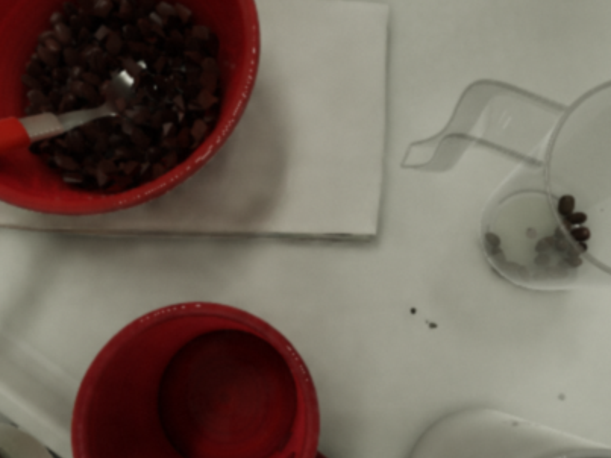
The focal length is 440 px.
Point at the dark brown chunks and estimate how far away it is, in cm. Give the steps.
Pixel: (209, 87)
Edge pixels: (84, 172), (219, 87)
Size in the image = √((219 − 84)² + (172 − 87)²) = 160 px
True size ≈ 8.7 cm
Distance = focal length × true size / size in the image = 440 × 8.7 / 160 = 23.9 cm
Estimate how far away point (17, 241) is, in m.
0.25
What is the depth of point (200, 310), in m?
0.17
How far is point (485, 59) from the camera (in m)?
0.26
